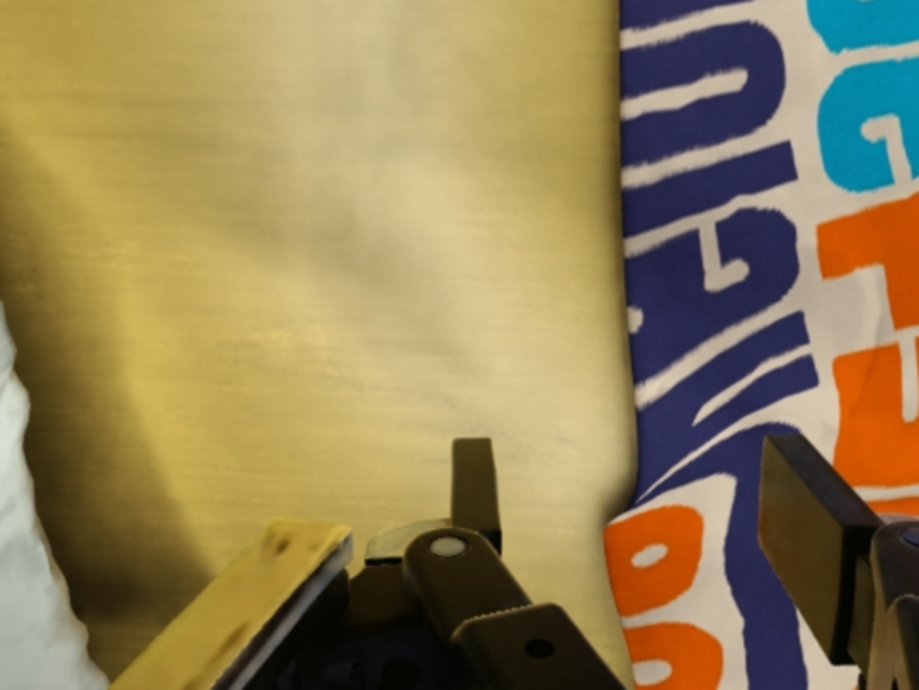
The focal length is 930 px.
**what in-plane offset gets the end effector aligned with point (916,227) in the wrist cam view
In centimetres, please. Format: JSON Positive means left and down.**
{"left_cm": -6.2, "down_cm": -4.2}

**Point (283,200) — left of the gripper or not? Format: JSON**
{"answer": true}

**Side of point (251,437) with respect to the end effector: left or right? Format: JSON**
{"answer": "left"}

